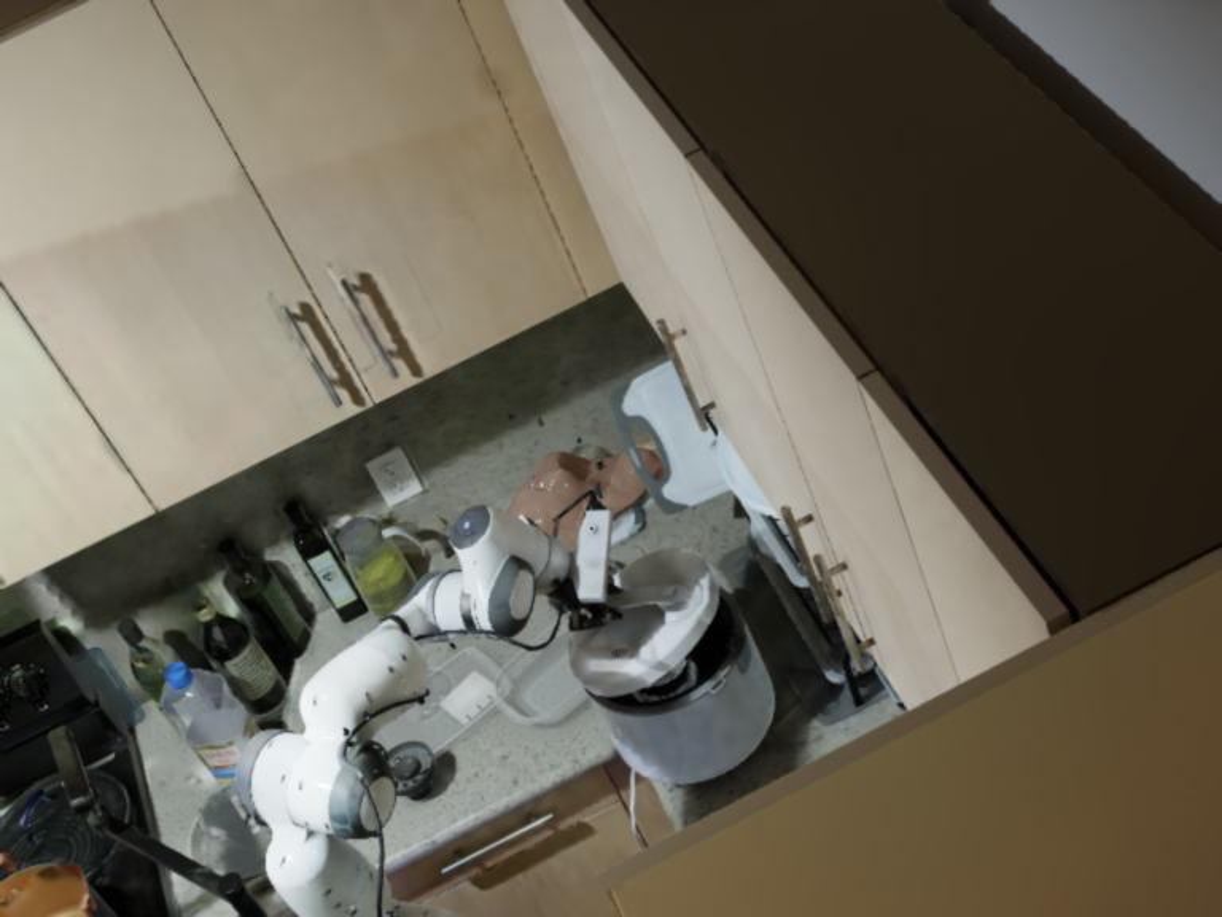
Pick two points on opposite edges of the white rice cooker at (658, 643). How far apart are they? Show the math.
Real size ≈ 34.2 cm
Opposite edges: (617, 573), (730, 768)
Apparent size = sqrt((730 - 617)^2 + (768 - 573)^2) = 225 px
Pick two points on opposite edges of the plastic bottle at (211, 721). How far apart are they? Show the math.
Real size ≈ 10.8 cm
Opposite edges: (186, 741), (238, 701)
Apparent size = sqrt((238 - 186)^2 + (741 - 701)^2) = 66 px
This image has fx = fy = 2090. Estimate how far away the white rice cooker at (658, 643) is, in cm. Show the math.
Depth = focal length * real size / apparent size = 2090 * 34.2 / 225 = 317.7 cm
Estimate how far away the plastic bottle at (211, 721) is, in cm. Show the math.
Depth = focal length * real size / apparent size = 2090 * 10.8 / 66 = 342.0 cm
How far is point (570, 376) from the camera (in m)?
3.648
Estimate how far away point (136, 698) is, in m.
3.735
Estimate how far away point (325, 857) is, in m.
2.600
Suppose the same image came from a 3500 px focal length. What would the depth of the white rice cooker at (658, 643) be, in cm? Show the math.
Depth = focal length * real size / apparent size = 3500 * 34.2 / 225 = 532.0 cm
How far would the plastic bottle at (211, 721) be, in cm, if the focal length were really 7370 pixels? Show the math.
Depth = focal length * real size / apparent size = 7370 * 10.8 / 66 = 1206.0 cm
